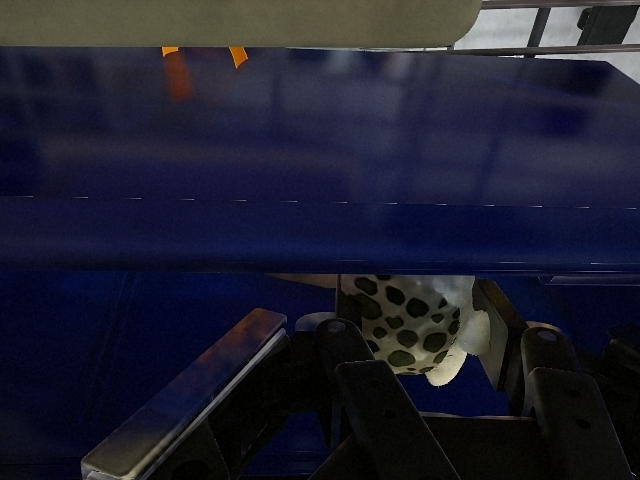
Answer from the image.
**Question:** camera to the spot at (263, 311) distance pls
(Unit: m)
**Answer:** Roughly 0.119 m.

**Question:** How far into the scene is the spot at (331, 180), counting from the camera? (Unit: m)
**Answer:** Roughly 0.122 m.

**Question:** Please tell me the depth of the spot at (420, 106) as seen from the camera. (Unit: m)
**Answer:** Roughly 0.157 m.

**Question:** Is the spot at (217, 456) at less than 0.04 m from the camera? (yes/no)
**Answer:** No.

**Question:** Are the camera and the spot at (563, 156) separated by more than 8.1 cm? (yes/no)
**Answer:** Yes.

